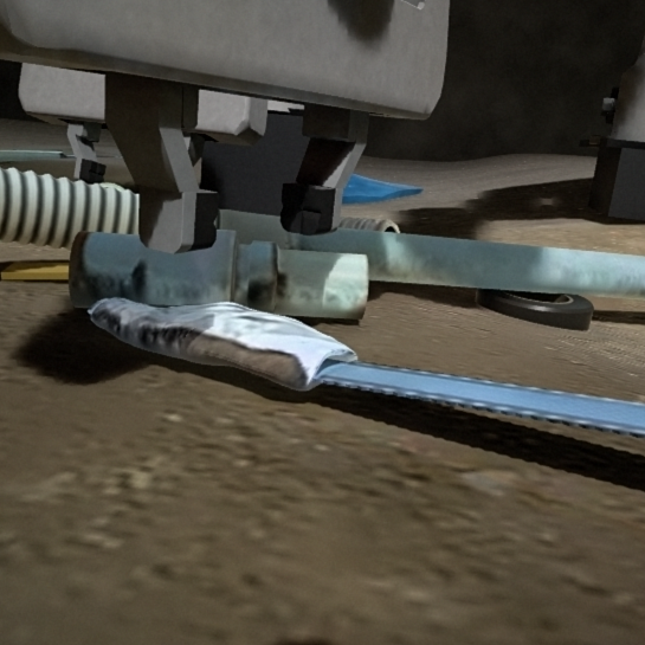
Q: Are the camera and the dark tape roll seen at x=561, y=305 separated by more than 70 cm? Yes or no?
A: no
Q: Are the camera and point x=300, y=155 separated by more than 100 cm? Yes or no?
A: no
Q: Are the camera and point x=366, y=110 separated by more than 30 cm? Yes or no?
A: no
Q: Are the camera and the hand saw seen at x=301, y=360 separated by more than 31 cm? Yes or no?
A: no
